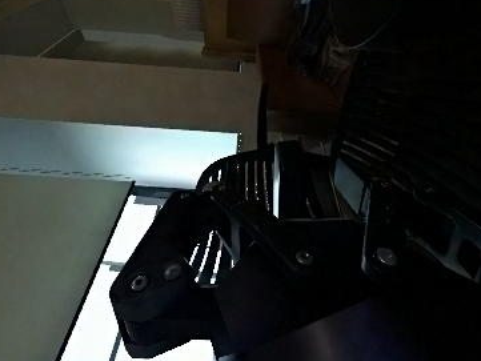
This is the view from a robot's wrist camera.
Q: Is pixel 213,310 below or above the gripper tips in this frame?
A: below
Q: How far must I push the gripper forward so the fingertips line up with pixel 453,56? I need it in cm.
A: 19.9 cm
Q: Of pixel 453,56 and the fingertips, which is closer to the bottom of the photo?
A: the fingertips
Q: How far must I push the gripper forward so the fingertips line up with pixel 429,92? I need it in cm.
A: 23.2 cm
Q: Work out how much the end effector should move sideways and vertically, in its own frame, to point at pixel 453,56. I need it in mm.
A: 275 mm right, then 82 mm up
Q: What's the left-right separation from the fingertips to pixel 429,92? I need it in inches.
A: 11.1 in right
